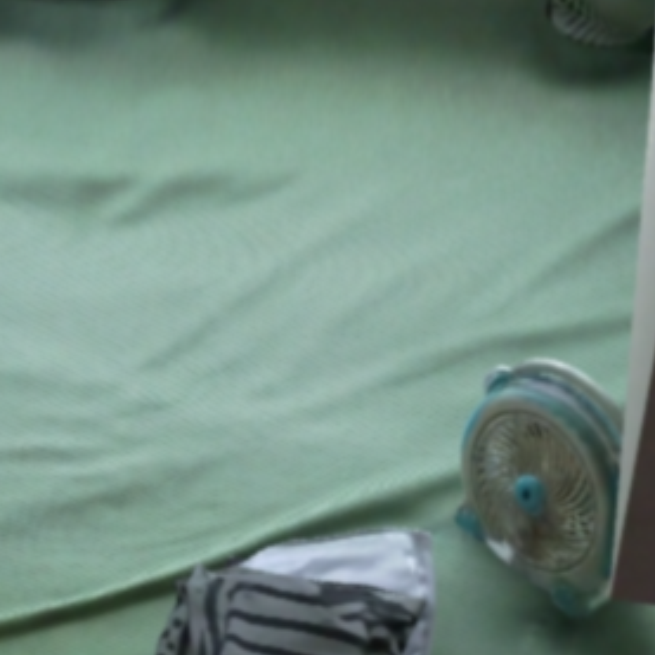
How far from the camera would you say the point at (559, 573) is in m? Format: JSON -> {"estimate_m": 4.07}
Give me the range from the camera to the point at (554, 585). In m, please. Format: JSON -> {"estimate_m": 4.08}
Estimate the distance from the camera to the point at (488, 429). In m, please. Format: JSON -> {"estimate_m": 4.08}
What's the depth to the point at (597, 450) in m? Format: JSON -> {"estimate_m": 3.97}
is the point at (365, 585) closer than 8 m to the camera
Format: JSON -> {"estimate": true}
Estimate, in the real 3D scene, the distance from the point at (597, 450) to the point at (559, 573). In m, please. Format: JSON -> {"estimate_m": 0.18}
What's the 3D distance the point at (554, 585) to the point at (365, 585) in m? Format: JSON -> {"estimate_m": 0.26}
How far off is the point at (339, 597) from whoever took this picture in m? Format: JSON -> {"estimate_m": 3.90}
